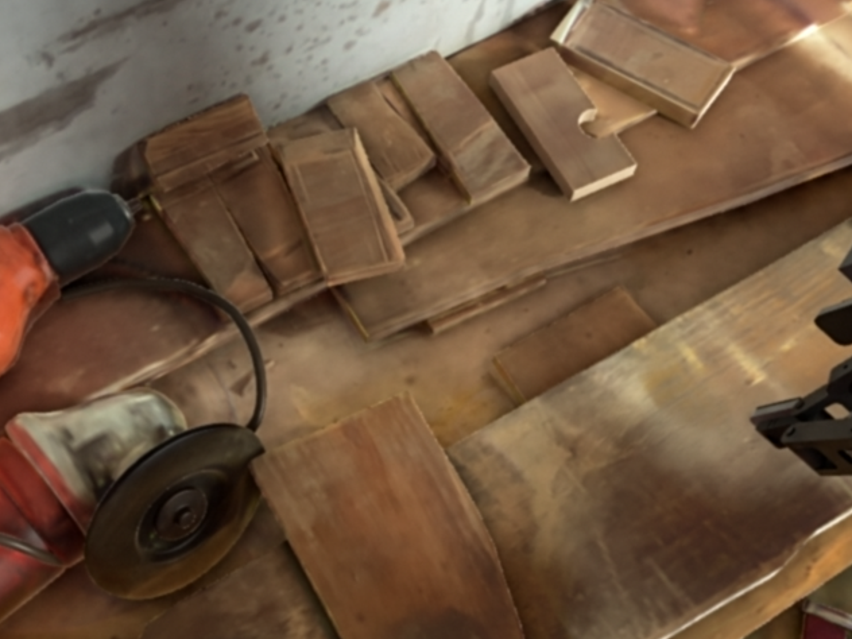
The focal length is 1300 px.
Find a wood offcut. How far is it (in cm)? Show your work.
Position in the image: (661, 55)
Endpoints: (561, 21), (714, 98)
Size in the image = sqrt((714 - 561)^2 + (98 - 21)^2) = 171 px
True size: about 10.5 cm
Distance = focal length * true size / size in the image = 1300 * 10.5 / 171 = 79.8 cm
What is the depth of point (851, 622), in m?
0.708
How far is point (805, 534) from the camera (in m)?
0.673
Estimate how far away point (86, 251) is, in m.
0.705
